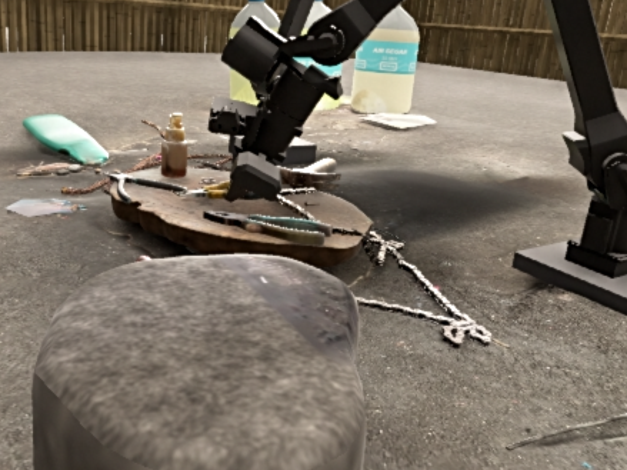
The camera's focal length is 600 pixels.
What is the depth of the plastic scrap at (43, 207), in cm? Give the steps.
Actual size: about 11.2 cm
Opposite edges: (7, 209), (85, 205)
Apparent size = sqrt((85 - 7)^2 + (209 - 205)^2) = 78 px
Distance from the camera = focal length * actual size / apparent size = 600 * 11.2 / 78 = 86.2 cm
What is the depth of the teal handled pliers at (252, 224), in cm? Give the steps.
Actual size: about 16.1 cm
Opposite edges: (203, 217), (330, 235)
Apparent size = sqrt((330 - 203)^2 + (235 - 217)^2) = 128 px
Distance from the camera = focal length * actual size / apparent size = 600 * 16.1 / 128 = 75.5 cm
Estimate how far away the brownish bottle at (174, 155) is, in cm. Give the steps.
Actual size: about 9.5 cm
Opposite edges: (174, 117), (174, 178)
Apparent size = 178 - 117 = 61 px
Distance from the camera = focal length * actual size / apparent size = 600 * 9.5 / 61 = 93.4 cm
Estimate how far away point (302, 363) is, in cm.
30.8
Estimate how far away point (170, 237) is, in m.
0.75
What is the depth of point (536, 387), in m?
0.52
